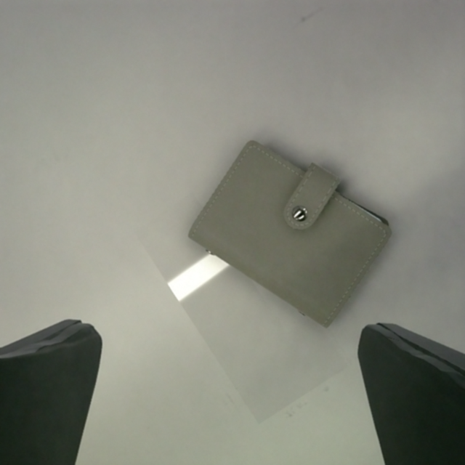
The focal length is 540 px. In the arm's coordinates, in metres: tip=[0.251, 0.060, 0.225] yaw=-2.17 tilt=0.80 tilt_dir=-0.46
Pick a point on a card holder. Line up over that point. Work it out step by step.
Card holder: at (310, 225)
Where the gripper would land: (275, 280)
Gap right in the image ≈ 0.022 m
Gap up in the image ≈ 0.034 m
Image right, in the arm's axes = (cos(yaw), sin(yaw)) = (cos(-2.17), sin(-2.17)) = (-0.564, -0.826)
Image up, in the arm's axes = (-sin(yaw), cos(yaw)) = (0.826, -0.564)
Move = gap right × image right + gap up × image up = 0.022 × (-0.564, -0.826) + 0.034 × (0.826, -0.564) = (0.016, -0.037) m
Target = tip + move = (0.251, 0.060) + (0.016, -0.037) = (0.267, 0.023) m
Length of the move = √(0.016² + (-0.037)²) = 0.040 m
Already lined up (within 0.02 m)? 0.040 ≥ 0.02, so no
